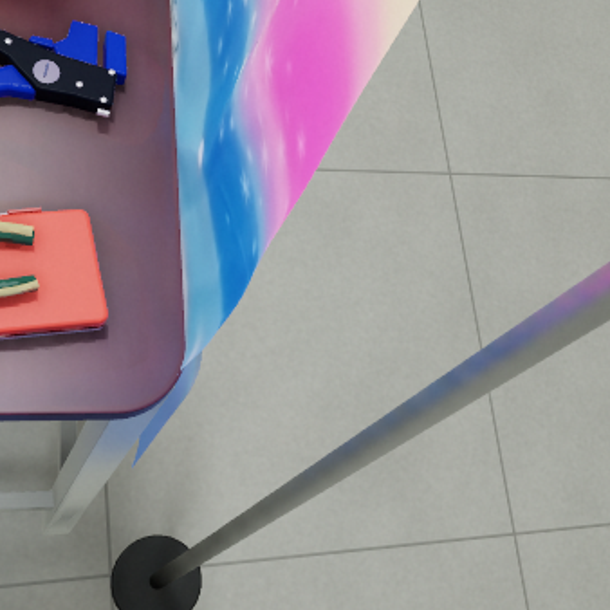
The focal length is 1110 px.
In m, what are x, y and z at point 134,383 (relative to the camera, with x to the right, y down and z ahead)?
(-0.123, 0.056, 0.816)

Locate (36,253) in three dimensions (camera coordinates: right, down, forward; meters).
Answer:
(-0.191, -0.037, 0.804)

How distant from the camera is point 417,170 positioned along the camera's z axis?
184.6 cm

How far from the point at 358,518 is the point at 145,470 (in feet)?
1.028

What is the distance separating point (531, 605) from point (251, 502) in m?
0.447

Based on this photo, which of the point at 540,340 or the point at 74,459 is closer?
the point at 540,340

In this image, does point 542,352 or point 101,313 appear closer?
point 542,352

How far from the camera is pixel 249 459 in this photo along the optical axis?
5.237ft

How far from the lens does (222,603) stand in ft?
4.984

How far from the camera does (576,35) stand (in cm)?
205.6

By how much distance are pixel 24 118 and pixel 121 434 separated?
282 mm

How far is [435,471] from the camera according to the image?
1.674 m

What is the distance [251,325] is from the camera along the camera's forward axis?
5.462 feet

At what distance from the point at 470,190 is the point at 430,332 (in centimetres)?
27.6

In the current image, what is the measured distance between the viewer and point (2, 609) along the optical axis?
4.716ft

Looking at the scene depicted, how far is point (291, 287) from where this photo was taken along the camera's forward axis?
1705 mm
